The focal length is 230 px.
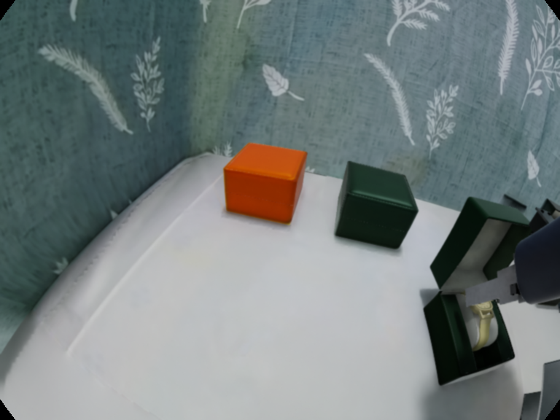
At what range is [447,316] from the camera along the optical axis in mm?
183

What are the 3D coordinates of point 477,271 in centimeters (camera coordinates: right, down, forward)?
(27.0, 8.4, 22.8)

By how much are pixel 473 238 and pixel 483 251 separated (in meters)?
0.093

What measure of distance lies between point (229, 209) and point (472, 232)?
0.318 m

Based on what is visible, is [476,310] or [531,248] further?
[476,310]

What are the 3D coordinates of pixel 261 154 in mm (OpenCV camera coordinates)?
(-28, -83, 342)

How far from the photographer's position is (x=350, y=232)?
1.037 feet

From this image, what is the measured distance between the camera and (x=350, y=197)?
0.283 meters

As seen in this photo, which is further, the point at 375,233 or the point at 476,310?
the point at 375,233

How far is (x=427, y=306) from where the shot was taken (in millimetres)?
222

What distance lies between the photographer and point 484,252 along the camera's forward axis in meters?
0.215

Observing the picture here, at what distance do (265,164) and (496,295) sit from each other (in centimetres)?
31.2

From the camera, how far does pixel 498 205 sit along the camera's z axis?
17.5 cm

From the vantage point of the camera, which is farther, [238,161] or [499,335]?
[238,161]

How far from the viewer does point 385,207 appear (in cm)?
27.7

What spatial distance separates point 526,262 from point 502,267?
18.2 cm

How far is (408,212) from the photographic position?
271mm
